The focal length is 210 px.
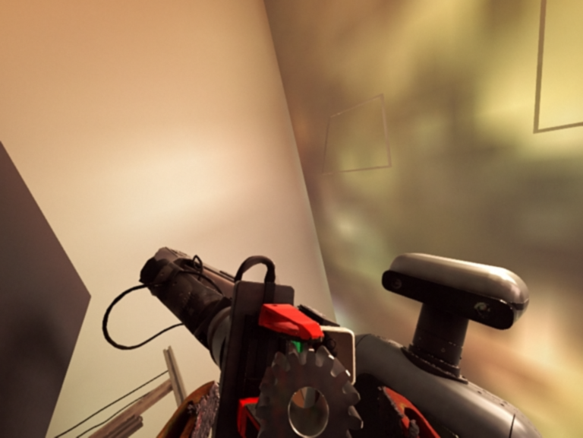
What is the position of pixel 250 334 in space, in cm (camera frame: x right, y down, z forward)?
(-3.1, 8.9, 16.5)

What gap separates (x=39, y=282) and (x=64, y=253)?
0.312 meters

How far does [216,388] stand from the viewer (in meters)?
0.080

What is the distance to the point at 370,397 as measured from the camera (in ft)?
1.060

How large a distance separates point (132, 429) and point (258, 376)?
117.4 centimetres

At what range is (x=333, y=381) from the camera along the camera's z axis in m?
0.088

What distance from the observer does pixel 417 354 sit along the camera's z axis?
1.118 ft

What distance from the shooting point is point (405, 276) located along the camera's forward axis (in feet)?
1.222

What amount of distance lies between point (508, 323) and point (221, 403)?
1.129 feet

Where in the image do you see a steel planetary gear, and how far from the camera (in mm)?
(278, 388), 87 mm

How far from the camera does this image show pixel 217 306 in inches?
11.78

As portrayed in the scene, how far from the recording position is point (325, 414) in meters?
0.088

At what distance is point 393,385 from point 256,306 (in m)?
0.287

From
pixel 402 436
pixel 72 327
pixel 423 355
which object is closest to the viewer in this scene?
pixel 402 436

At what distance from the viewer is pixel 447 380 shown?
30.0 centimetres

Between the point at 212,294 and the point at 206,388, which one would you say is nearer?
the point at 206,388

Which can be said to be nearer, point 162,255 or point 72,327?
point 162,255

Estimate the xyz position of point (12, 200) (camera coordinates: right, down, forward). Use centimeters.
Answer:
(-75.0, -5.0, 57.7)
